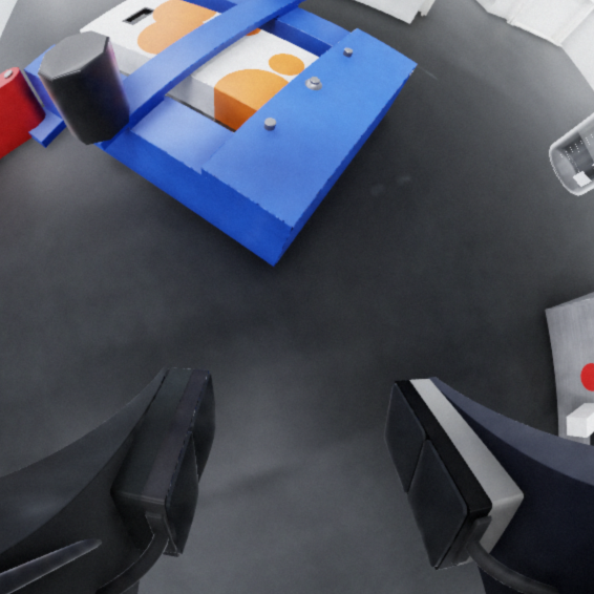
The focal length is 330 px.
(1) Which is more close to camera, the point at (211, 293) or the point at (465, 217)?
Solution: Between the point at (211, 293) and the point at (465, 217), the one closer to the camera is the point at (211, 293).
(2) camera to the point at (481, 369) distance pls
Use mm.
Solution: Looking through the camera, the point at (481, 369) is about 155 millimeters away.
(3) camera to the point at (161, 5) distance pls
Use mm.
Solution: The estimated depth of the point at (161, 5) from the camera is 116 millimeters.
(4) depth from camera for the point at (164, 314)
Use mm.
Solution: The photo places the point at (164, 314) at a depth of 130 millimeters.
(5) The point at (251, 150) nearer to the lens than the point at (396, 1)?
Solution: Yes
(6) How far would I have to move to get from the point at (481, 369) to the point at (211, 293) in a straight line, in mm?
Solution: Measured in 3D, the distance from the point at (481, 369) to the point at (211, 293) is 140 millimeters.
